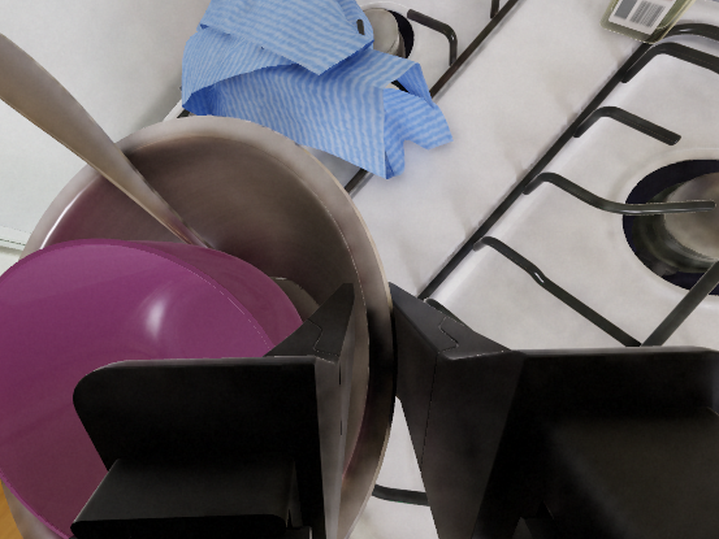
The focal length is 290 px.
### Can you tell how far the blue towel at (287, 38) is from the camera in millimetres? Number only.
187

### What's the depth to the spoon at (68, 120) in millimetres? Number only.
107

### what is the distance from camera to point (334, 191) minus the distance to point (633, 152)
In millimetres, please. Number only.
-146

